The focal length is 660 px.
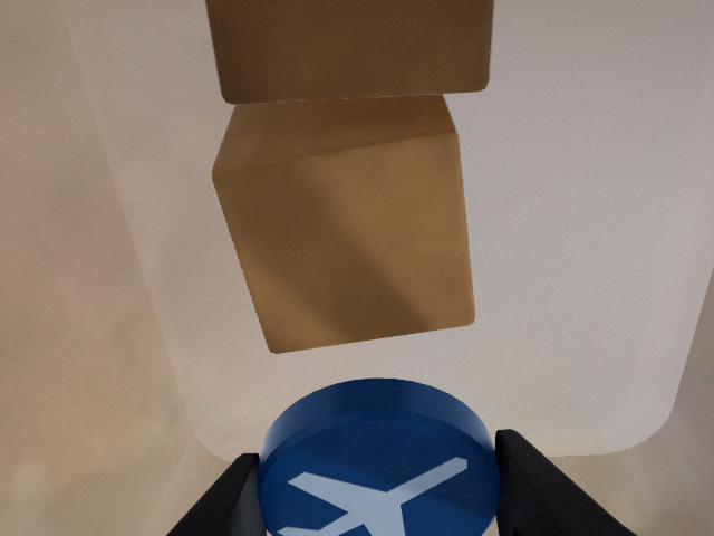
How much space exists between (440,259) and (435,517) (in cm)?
4.7

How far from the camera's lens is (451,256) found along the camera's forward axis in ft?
0.282

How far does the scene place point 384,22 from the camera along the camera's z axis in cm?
6.9

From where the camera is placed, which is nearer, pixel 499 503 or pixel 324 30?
pixel 324 30

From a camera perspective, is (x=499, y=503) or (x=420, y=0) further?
(x=499, y=503)

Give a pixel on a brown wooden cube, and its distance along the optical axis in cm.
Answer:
(300, 207), 8.1 cm

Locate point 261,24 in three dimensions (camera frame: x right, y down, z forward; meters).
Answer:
(-0.010, -0.025, 0.069)

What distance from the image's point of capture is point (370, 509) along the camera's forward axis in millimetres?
107

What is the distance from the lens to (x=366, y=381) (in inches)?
4.03

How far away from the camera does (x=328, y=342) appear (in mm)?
94

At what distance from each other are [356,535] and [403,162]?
6.6 cm

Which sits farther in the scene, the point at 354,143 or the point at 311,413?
the point at 311,413

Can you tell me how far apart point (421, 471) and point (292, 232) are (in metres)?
0.044

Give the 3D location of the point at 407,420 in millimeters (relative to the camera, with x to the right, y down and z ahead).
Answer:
(7, 22, 97)

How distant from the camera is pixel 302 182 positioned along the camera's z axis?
8.0 centimetres

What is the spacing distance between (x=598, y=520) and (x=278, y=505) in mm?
52

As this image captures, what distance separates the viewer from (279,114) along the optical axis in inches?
3.55

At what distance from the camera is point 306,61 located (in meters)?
0.071
